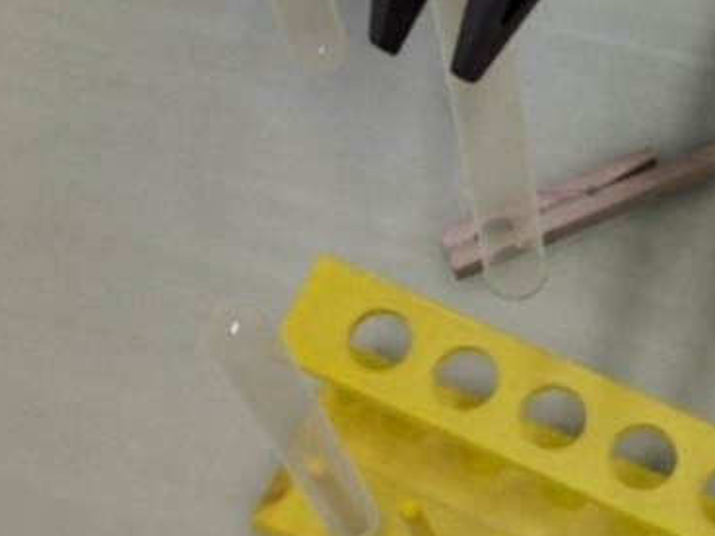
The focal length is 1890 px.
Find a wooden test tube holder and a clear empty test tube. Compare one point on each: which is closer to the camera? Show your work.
Wooden test tube holder: pixel (618, 195), depth ≈ 73.8 cm
Clear empty test tube: pixel (508, 251), depth ≈ 56.4 cm
Compare the depths: 56.4 < 73.8
Closer to the camera: clear empty test tube
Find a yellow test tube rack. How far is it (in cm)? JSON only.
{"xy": [517, 503], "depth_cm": 68.9}
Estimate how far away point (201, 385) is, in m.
0.734
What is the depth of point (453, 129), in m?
0.769
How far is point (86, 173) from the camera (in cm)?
77.5
